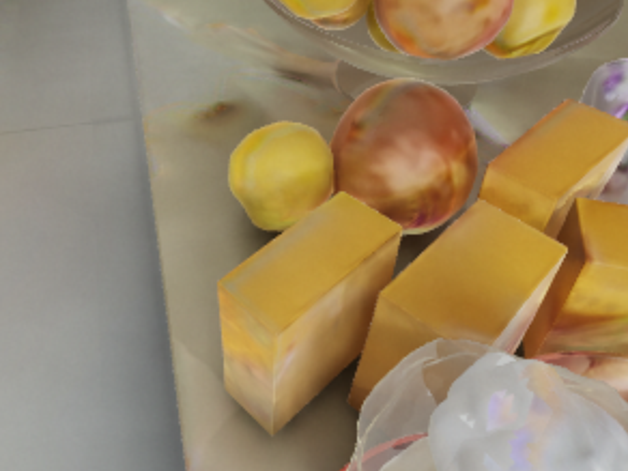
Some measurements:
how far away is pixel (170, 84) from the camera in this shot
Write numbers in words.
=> Fifty-seven centimetres.
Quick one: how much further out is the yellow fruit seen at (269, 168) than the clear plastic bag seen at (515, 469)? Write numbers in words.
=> Eighteen centimetres.
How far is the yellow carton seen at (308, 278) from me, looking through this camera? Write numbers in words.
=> Thirty centimetres.
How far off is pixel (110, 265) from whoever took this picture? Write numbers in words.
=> One hundred centimetres.
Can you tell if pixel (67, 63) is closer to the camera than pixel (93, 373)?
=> Nope.
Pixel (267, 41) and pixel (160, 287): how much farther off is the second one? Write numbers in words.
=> Thirty-four centimetres.
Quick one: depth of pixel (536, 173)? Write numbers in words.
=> Thirty-six centimetres.
